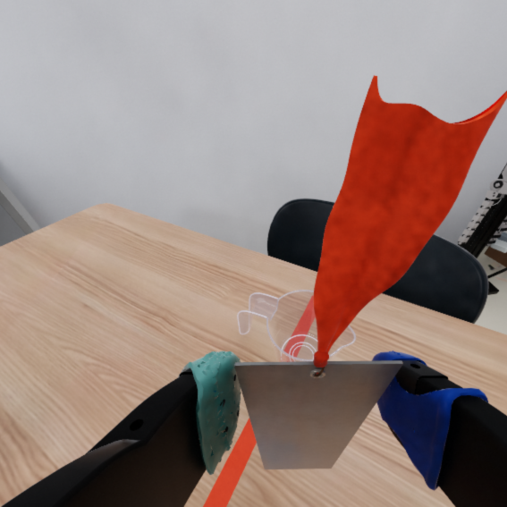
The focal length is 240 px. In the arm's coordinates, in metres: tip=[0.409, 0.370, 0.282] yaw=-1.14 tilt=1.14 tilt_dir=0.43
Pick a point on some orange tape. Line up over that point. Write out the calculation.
Orange tape: pixel (222, 498)
Spot straight below the gripper: (292, 473)
Gap right in the picture ≈ -0.067 m
Gap up in the picture ≈ -0.017 m
Picture right, in the arm's axes = (cos(yaw), sin(yaw)) = (cos(-1.14), sin(-1.14)) = (0.418, -0.909)
Picture up, in the arm's axes = (-sin(yaw), cos(yaw)) = (0.909, 0.418)
Move = gap right · picture right + gap up · picture up = -0.067 · (0.418, -0.909) + (-0.017) · (0.909, 0.418) = (-0.043, 0.054) m
Goal = tip + move = (0.409, 0.370) + (-0.043, 0.054) = (0.366, 0.424) m
Length of the move = √((-0.043)² + 0.054²) = 0.069 m
Lined up before moving (within 0.02 m)? 0.069 ≥ 0.02, so no
